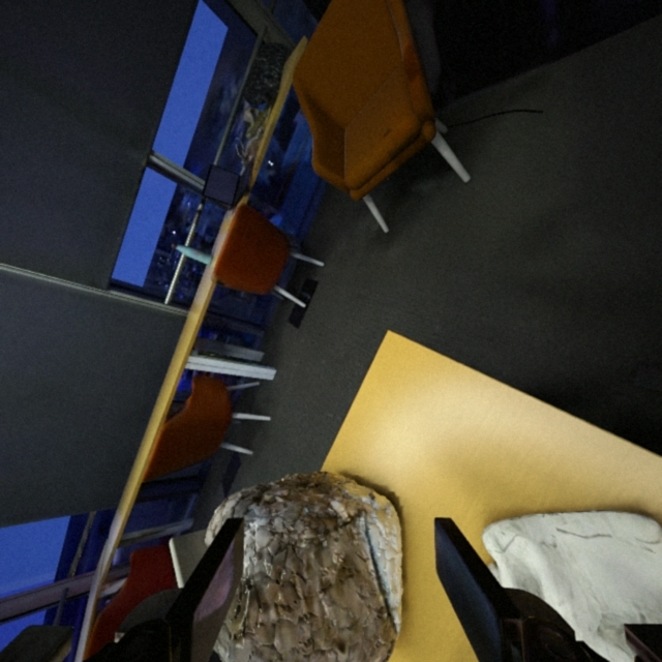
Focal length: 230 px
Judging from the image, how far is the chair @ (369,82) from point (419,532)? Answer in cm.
Approximately 169.3 centimeters.
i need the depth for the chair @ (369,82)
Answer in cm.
Approximately 112.8 centimeters.
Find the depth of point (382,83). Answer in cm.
Approximately 112.1 centimeters.
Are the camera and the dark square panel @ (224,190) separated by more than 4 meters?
No.
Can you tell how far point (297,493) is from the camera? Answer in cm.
Approximately 25.9 centimeters.
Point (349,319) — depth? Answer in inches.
Approximately 60.3 inches.
